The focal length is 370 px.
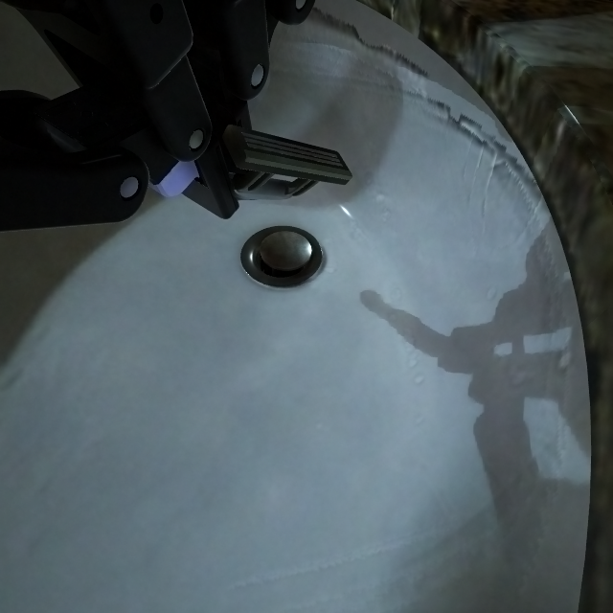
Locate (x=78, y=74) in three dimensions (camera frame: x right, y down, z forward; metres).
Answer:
(-0.046, -0.046, 0.075)

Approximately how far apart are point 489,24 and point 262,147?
0.312 feet

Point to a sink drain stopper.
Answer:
(288, 256)

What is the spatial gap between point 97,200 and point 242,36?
0.043 metres

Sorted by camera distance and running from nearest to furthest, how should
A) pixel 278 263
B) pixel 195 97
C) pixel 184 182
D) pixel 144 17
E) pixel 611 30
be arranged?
pixel 144 17
pixel 195 97
pixel 184 182
pixel 611 30
pixel 278 263

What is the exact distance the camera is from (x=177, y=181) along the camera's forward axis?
0.304 feet

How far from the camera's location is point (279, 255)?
0.258 metres

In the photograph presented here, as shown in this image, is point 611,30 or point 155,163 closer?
point 155,163

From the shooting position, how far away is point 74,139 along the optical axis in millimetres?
67

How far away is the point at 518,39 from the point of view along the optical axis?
11.6 centimetres

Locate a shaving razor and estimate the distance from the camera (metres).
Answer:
[249, 147], 0.088 metres

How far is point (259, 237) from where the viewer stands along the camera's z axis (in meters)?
0.280

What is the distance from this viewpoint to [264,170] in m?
0.092

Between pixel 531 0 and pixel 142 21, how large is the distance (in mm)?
154

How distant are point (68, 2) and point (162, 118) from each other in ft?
0.071

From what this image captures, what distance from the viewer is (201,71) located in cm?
8.8

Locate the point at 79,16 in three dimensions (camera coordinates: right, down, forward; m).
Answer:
(-0.034, -0.043, 0.055)

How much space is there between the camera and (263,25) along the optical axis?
0.078 metres

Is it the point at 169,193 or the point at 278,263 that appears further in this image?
the point at 278,263
